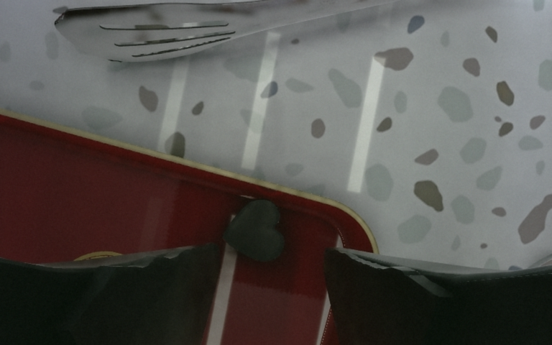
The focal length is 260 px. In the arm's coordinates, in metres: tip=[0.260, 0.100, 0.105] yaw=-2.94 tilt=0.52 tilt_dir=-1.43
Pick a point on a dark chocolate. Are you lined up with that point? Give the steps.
Dark chocolate: pixel (267, 246)
Going straight down, the gripper lands at: (269, 230)
Error right in the image ~ -0.001 m
Error up in the image ~ -0.008 m
Image right, in the arm's axes = (cos(yaw), sin(yaw)) = (cos(-2.94), sin(-2.94)) = (-0.980, -0.200)
Image up, in the arm's axes = (-sin(yaw), cos(yaw)) = (0.200, -0.980)
Move = error right * image right + error up * image up = -0.001 * (-0.980, -0.200) + (-0.008) * (0.200, -0.980) = (-0.001, 0.008) m
Goal = tip + move = (0.260, 0.100) + (-0.001, 0.008) = (0.259, 0.108) m
Distance to move = sqrt((-0.001)**2 + 0.008**2) = 0.008 m
Lined up (within 0.02 m)? 0.008 < 0.02, so yes
